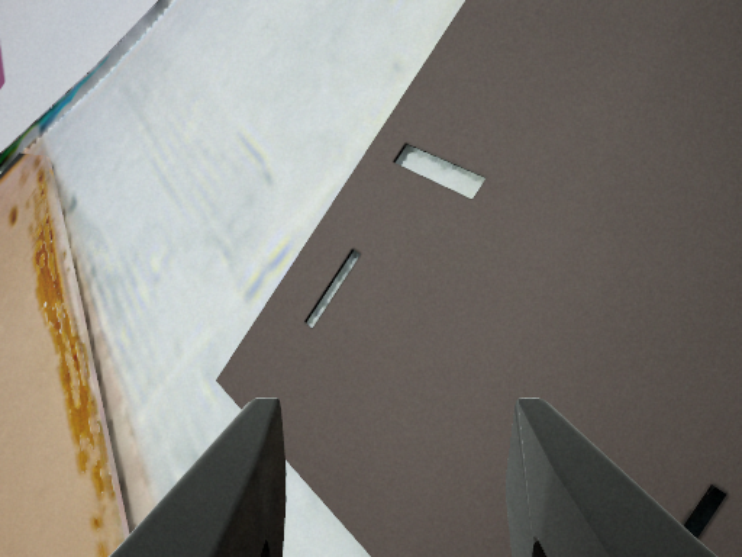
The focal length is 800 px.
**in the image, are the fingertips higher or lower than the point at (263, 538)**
Higher.

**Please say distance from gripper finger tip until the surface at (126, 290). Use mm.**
301 mm.

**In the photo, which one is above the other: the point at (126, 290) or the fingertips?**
The point at (126, 290).

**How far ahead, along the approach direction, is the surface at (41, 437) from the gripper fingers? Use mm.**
187 mm.

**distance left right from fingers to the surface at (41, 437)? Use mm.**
145 mm to the left.

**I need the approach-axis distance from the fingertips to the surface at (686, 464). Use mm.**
60 mm.

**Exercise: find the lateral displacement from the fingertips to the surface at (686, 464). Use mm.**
67 mm to the right.

